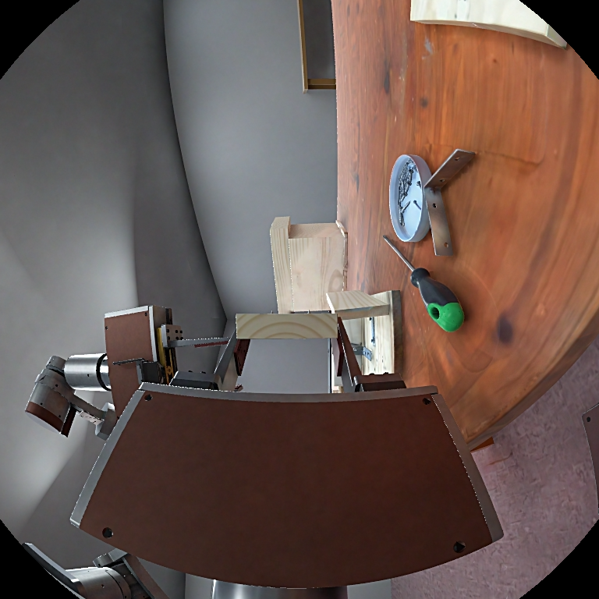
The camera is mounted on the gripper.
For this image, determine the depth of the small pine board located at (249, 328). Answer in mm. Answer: 153
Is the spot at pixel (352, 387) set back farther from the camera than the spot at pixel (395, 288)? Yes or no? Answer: no
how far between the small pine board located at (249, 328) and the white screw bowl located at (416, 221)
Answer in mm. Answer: 207
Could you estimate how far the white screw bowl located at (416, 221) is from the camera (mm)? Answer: 245
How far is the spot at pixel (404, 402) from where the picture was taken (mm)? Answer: 103
